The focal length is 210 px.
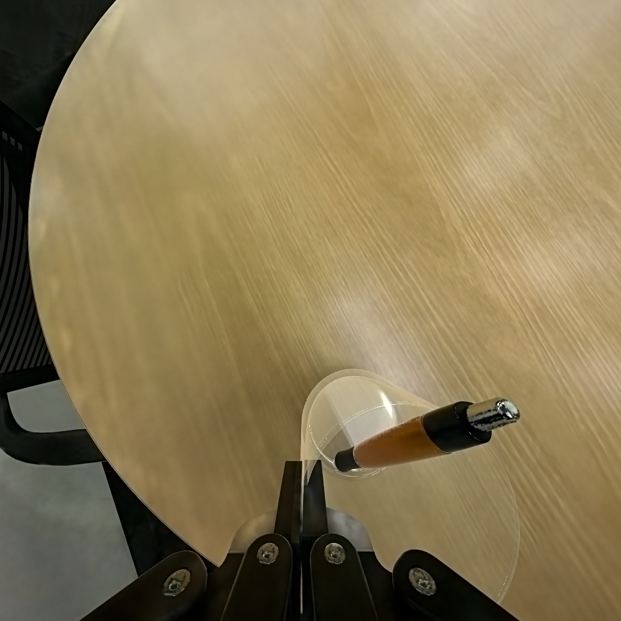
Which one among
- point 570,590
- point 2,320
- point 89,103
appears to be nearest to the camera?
point 570,590

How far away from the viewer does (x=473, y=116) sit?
24.1 centimetres

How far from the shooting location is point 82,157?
0.236 metres

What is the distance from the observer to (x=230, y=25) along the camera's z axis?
261 mm

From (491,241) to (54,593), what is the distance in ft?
4.039

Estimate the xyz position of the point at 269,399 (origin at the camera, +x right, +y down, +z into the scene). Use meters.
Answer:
(-0.039, 0.084, 0.201)

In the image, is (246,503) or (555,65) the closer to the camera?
(246,503)

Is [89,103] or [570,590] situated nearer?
[570,590]

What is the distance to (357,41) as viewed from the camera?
10.10 inches

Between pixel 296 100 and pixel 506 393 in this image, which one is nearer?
pixel 506 393

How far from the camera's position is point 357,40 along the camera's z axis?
0.257 metres

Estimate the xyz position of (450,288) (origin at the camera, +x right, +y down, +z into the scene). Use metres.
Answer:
(0.141, -0.023, 0.214)

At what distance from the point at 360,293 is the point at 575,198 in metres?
0.251

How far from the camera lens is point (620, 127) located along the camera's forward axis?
0.239 meters

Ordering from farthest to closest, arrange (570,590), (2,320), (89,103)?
(2,320)
(89,103)
(570,590)

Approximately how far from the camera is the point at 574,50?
0.830 feet

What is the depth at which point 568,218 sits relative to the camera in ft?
0.735

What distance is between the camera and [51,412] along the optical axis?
71.0 cm

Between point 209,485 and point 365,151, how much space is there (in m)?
0.372

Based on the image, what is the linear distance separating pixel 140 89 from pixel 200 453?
417mm

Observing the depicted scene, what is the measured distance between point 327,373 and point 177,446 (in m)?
0.154

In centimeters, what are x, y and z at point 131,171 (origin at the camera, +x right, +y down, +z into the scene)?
(-20.4, -15.8, 23.3)

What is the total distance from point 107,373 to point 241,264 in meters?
0.168
